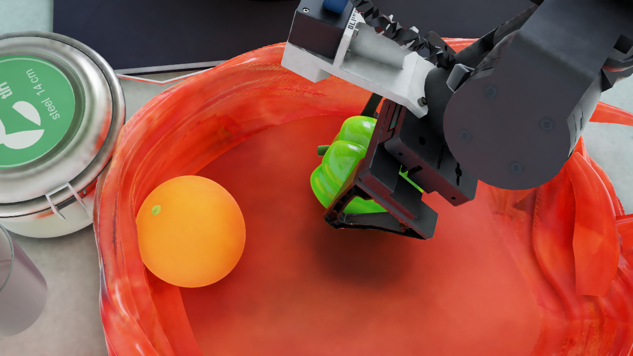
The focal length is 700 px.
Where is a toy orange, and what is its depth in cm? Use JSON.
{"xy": [205, 247], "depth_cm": 44.8}
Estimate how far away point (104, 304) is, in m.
0.44
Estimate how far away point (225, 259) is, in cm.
45.9
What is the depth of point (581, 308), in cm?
49.9
